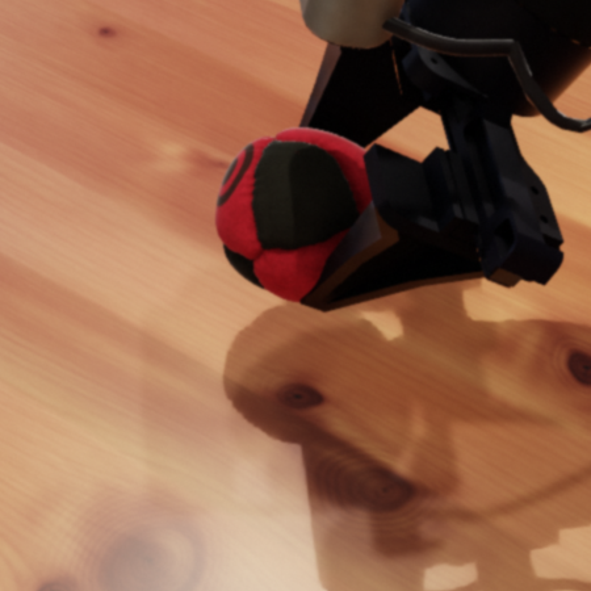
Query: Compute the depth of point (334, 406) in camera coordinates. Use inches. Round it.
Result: I'd say 21 inches.
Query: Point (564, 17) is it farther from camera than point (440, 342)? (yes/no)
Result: no
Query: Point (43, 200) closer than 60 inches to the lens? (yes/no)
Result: yes
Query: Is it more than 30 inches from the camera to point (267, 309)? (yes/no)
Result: no
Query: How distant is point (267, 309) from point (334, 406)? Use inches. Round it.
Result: About 2 inches.
